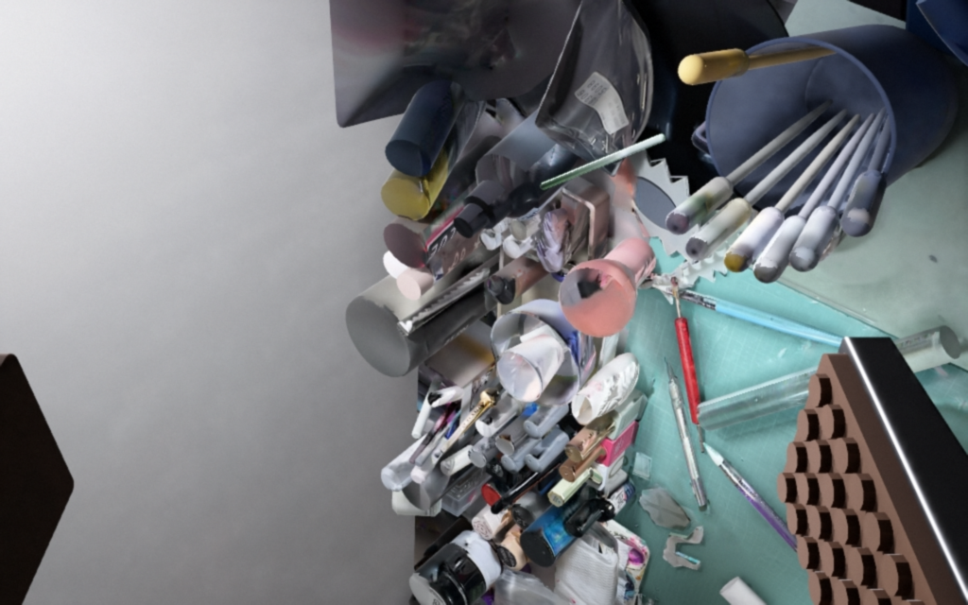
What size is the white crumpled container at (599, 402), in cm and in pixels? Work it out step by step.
Physical span ≈ 6.6 cm
Edge pixels: (576, 420), (637, 360)
Apparent span = √((637 - 576)² + (420 - 360)²) = 86 px
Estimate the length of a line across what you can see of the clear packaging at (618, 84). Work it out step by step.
Physical span ≈ 6.2 cm
Edge pixels: (557, 60), (652, 98)
Apparent span = √((652 - 557)² + (98 - 60)²) = 102 px
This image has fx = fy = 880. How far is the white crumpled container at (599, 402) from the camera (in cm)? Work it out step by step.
Distance from the camera = focal length · physical span / apparent span = 880 · 6.6 / 86 = 67.5 cm
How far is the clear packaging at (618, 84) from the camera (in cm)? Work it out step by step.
Distance from the camera = focal length · physical span / apparent span = 880 · 6.2 / 102 = 53.5 cm
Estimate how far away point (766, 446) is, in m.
0.641
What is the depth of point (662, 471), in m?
0.727
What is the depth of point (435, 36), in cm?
54.7
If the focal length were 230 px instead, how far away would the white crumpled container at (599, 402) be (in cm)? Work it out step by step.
Distance from the camera = focal length · physical span / apparent span = 230 · 6.6 / 86 = 17.7 cm
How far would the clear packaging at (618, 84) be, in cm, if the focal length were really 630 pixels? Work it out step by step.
Distance from the camera = focal length · physical span / apparent span = 630 · 6.2 / 102 = 38.3 cm
